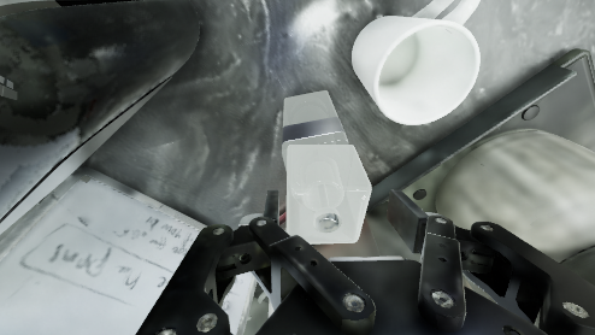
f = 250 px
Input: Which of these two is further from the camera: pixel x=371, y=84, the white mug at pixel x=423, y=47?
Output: the white mug at pixel x=423, y=47
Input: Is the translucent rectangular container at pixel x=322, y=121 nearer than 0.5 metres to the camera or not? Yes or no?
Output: yes
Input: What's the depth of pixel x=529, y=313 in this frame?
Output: ~0.095 metres
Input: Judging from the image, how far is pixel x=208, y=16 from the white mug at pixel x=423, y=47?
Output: ~0.191 metres
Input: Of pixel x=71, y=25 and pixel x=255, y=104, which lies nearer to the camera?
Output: pixel x=71, y=25
